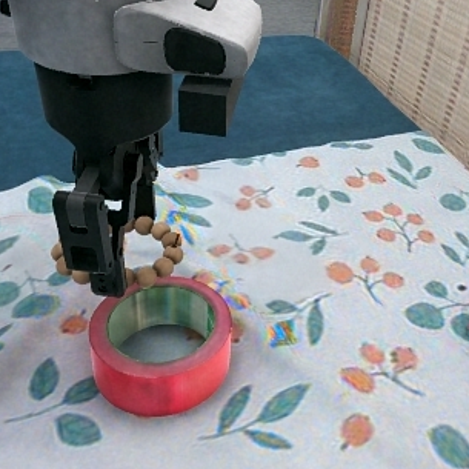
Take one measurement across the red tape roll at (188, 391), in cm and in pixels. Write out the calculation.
Physical size ≈ 9.8 cm
Edge pixels: (89, 345), (230, 345)
Size in pixels = 230 - 89 = 141 px
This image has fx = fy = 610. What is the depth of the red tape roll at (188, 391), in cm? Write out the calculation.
Distance from the camera = focal length * physical size / size in pixels = 610 * 9.8 / 141 = 42.4 cm
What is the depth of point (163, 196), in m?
0.620
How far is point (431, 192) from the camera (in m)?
0.712
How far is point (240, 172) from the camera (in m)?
0.696
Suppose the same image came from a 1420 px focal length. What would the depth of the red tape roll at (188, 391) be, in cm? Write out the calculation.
Distance from the camera = focal length * physical size / size in pixels = 1420 * 9.8 / 141 = 98.7 cm
